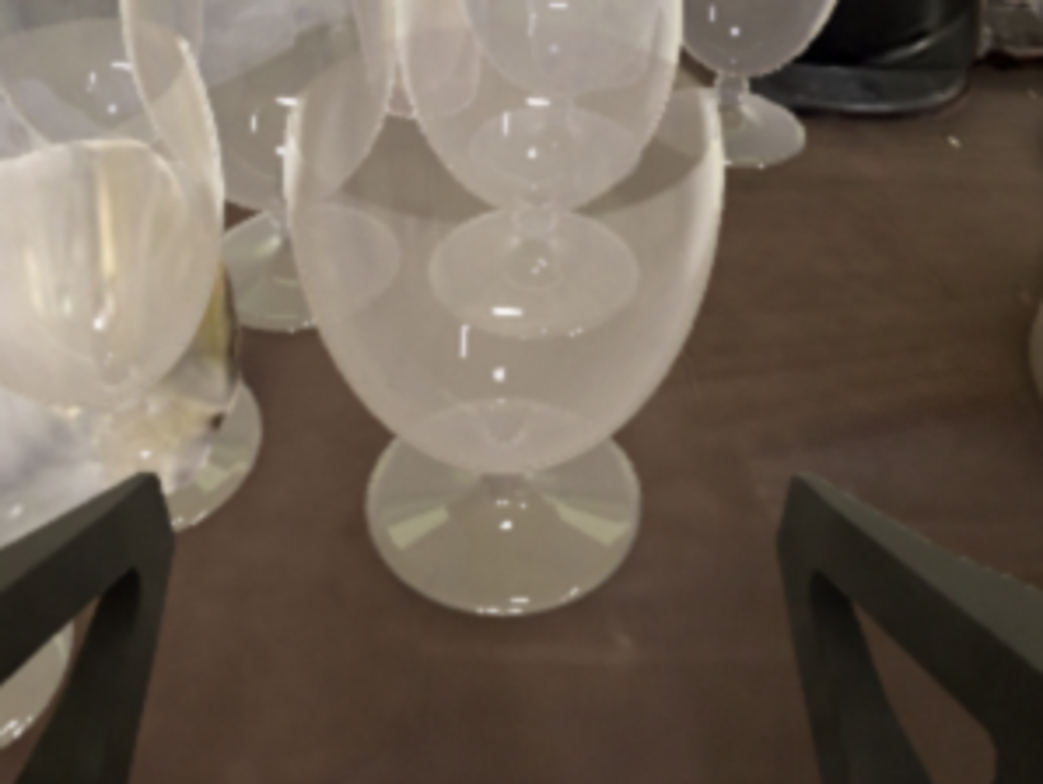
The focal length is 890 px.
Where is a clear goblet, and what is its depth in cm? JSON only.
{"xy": [460, 323], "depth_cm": 12.6}
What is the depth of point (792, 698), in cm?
16.6
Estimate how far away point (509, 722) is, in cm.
16.6
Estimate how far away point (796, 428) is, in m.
0.227
